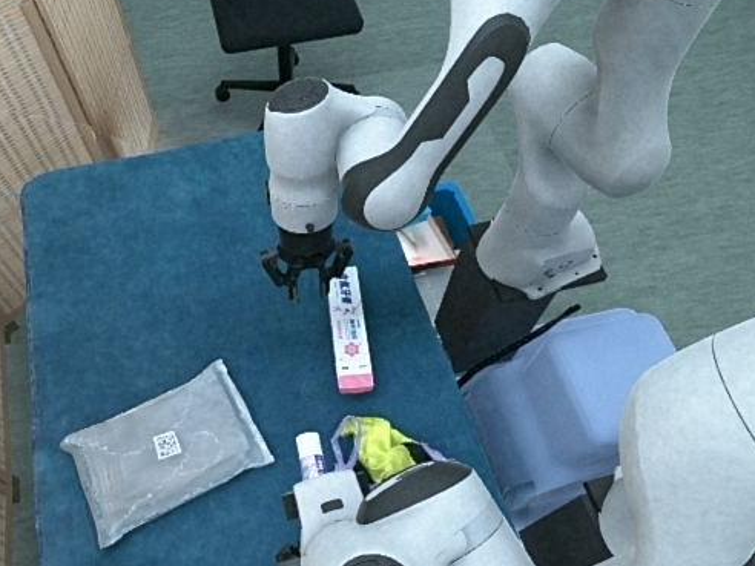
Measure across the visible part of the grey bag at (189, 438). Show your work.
Physical span: about 27.7 cm
Opposite edges: (84, 492), (248, 409)
Apparent span = sqrt((248 - 84)^2 + (492 - 409)^2) = 184 px
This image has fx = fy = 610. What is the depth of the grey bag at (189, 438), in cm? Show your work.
Distance = focal length * physical span / apparent span = 610 * 27.7 / 184 = 91.8 cm
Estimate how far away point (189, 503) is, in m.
0.94
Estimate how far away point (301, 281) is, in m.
1.13
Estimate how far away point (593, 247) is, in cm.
107.2
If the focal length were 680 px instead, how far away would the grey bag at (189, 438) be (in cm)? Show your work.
Distance = focal length * physical span / apparent span = 680 * 27.7 / 184 = 102.4 cm
